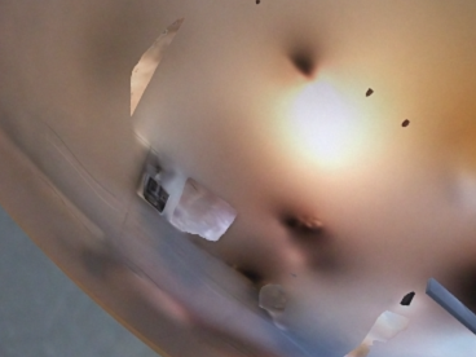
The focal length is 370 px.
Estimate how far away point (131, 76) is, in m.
0.76
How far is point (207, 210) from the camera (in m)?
0.88
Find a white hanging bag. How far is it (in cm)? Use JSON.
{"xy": [217, 215], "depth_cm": 87.6}
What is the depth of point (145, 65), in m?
0.72
